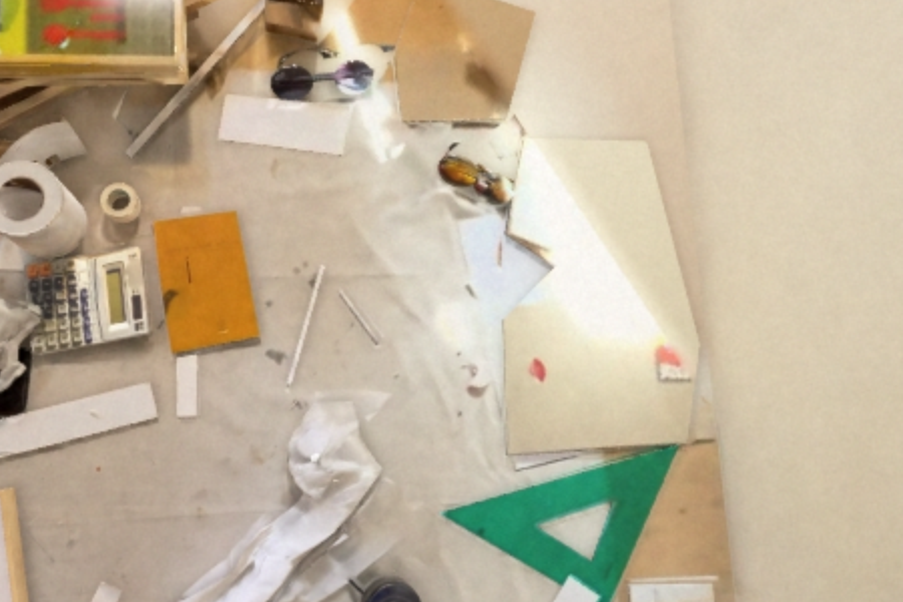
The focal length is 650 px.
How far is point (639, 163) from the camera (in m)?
0.903
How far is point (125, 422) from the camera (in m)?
0.741
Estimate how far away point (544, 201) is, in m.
0.870
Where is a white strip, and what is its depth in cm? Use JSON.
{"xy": [71, 416], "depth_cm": 73.3}
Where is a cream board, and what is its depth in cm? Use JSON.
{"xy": [627, 366], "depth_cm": 84.6}
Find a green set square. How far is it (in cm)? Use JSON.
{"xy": [524, 512], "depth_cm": 79.5}
